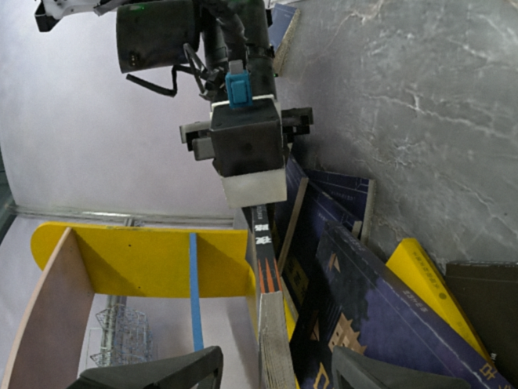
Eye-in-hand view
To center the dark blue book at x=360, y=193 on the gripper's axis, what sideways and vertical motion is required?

right: 6.5 centimetres, up: 8.7 centimetres

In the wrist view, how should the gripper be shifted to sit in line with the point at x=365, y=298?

right: 4.8 centimetres, up: 2.6 centimetres

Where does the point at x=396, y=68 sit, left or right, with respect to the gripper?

right

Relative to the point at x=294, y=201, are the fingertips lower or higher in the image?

lower

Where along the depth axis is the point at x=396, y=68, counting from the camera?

17.4 centimetres

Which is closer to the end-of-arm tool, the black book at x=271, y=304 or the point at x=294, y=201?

the black book at x=271, y=304

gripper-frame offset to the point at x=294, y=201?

right: 1.3 centimetres, up: 8.1 centimetres, forward: 15.4 centimetres

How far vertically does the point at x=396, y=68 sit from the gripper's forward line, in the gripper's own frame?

up: 18.1 centimetres

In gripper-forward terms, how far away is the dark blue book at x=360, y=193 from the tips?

9.4 centimetres

